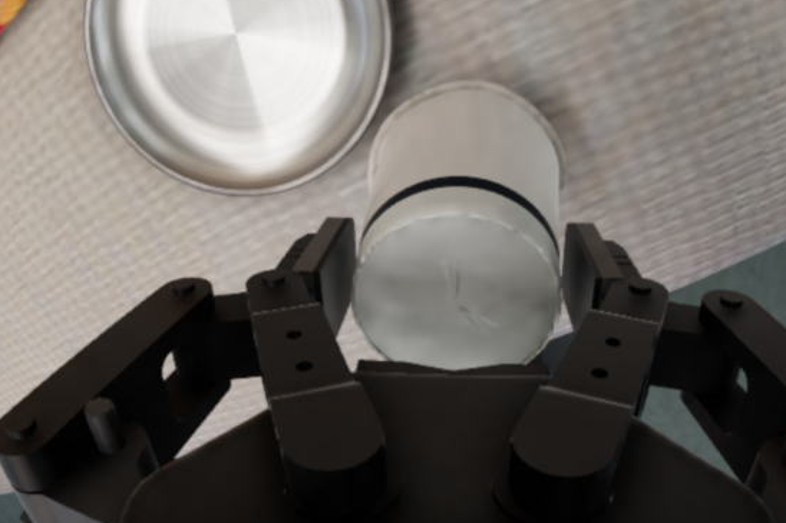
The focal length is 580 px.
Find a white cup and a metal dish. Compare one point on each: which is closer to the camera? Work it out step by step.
White cup: pixel (449, 178), depth ~ 13.8 cm
Metal dish: pixel (245, 22), depth ~ 21.7 cm
Comparison: 13.8 < 21.7
Closer to the camera: white cup
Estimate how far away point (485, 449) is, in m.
0.071
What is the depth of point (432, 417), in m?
0.076
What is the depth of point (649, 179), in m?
0.258
